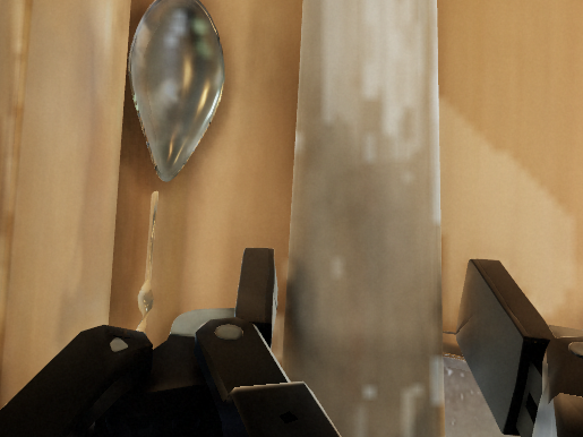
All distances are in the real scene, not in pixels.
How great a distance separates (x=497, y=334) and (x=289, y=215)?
7.6 centimetres

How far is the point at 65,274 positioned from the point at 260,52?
9.5 centimetres

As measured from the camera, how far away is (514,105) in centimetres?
21.6

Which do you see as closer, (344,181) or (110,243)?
(344,181)

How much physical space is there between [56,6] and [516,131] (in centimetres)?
13.5

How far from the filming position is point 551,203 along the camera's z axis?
0.213m

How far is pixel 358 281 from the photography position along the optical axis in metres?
0.157

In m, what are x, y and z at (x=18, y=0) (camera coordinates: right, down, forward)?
(-0.045, -0.036, 0.119)

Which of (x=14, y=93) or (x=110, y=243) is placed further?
(x=110, y=243)

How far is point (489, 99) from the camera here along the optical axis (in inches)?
8.50

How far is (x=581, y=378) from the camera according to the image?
12.1 centimetres

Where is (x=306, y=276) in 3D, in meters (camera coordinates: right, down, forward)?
(0.003, 0.013, 0.163)

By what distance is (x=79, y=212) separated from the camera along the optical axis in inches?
6.38

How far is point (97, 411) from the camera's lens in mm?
107

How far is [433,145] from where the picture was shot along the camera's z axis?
0.171 m

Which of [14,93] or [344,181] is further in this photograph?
[344,181]
